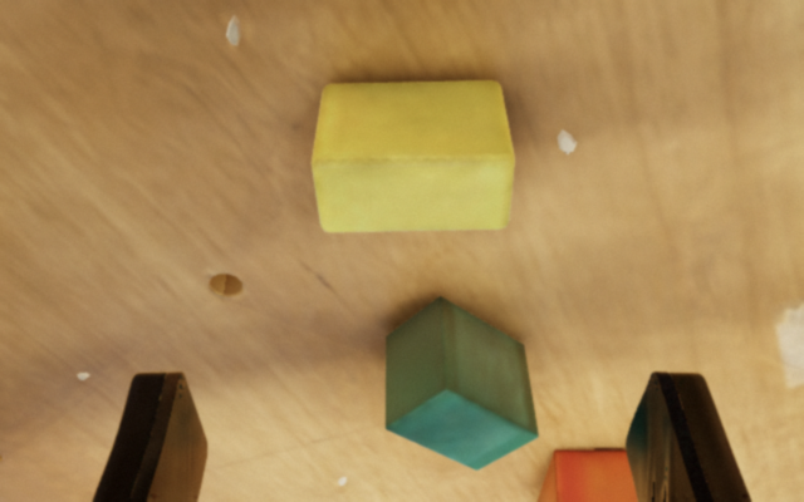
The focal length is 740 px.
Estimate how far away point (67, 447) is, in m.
0.26
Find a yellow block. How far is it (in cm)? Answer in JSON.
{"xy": [434, 177], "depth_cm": 13.6}
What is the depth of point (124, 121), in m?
0.16
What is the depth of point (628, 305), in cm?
20.6
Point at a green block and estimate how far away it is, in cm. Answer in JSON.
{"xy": [454, 377], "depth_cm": 18.4}
